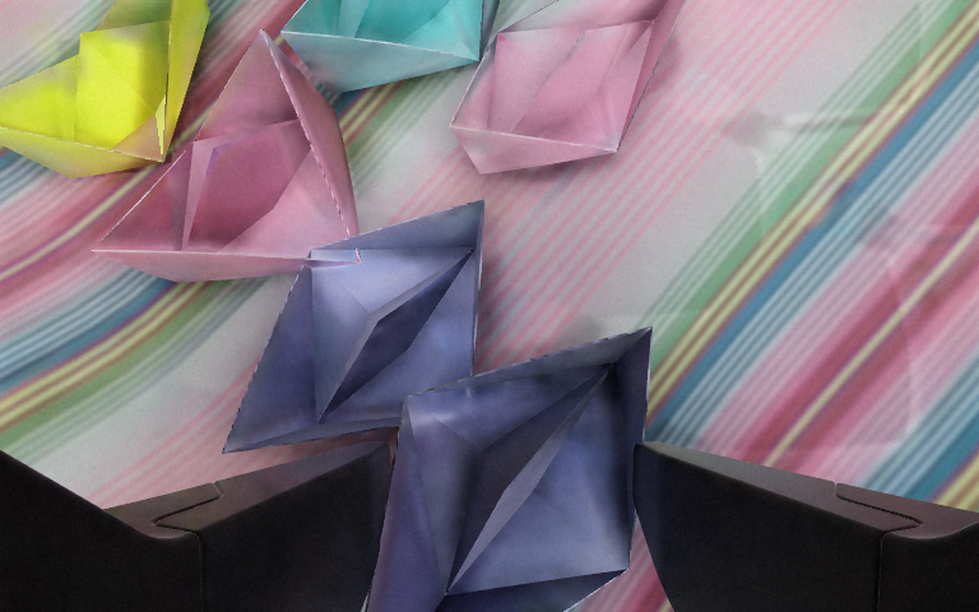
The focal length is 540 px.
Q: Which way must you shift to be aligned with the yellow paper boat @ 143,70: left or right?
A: left
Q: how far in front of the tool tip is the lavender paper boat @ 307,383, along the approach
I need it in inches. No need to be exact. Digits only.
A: 1
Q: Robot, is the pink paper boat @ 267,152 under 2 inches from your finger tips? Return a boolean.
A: false
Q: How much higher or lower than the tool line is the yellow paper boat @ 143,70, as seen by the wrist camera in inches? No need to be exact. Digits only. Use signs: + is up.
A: 3
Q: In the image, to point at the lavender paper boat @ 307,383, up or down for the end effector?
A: up
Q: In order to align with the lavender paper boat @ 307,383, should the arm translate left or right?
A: left
